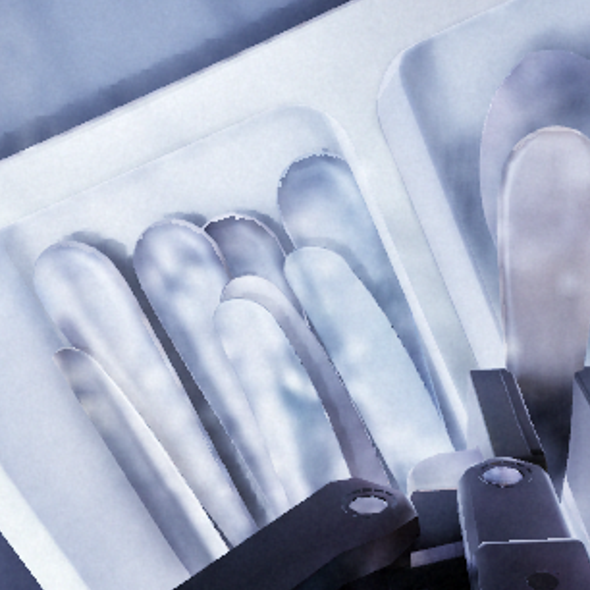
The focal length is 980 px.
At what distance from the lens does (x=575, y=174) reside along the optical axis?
149mm

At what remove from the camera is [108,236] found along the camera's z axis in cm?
22.1

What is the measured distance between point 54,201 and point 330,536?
0.090 meters

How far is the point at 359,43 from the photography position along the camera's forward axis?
162 mm

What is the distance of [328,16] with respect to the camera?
0.527ft

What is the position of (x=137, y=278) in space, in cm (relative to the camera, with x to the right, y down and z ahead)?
(-3.5, -0.3, 22.4)

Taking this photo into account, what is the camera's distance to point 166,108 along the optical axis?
0.548ft

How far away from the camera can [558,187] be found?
0.490 ft

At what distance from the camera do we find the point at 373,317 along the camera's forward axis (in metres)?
0.212

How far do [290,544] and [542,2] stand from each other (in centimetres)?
13.5

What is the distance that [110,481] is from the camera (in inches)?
8.94

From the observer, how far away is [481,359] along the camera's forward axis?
7.38 inches

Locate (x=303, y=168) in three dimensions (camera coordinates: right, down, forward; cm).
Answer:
(0.2, -2.6, 20.8)

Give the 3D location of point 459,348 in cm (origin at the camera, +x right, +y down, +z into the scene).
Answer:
(3.1, 1.0, 18.1)
